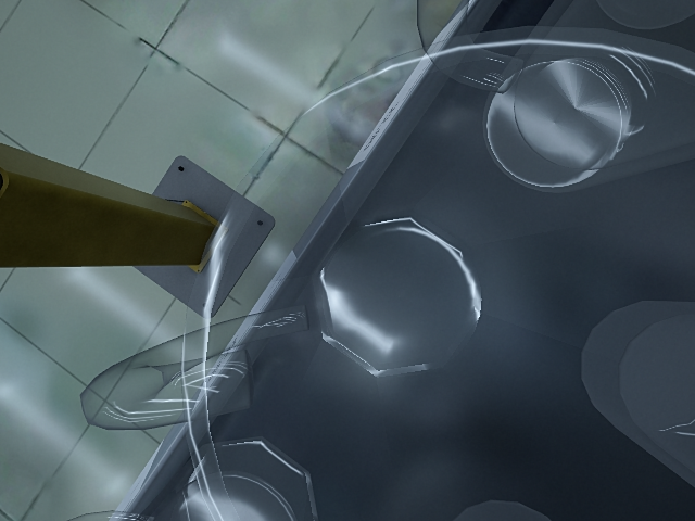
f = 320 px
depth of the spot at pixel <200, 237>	0.939 meters.
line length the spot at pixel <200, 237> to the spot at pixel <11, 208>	0.568 meters.
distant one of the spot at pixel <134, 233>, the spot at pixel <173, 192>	The spot at pixel <173, 192>.
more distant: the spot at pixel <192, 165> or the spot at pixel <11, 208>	The spot at pixel <192, 165>.
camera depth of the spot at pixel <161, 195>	1.054 meters.
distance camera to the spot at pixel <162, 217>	0.709 meters.
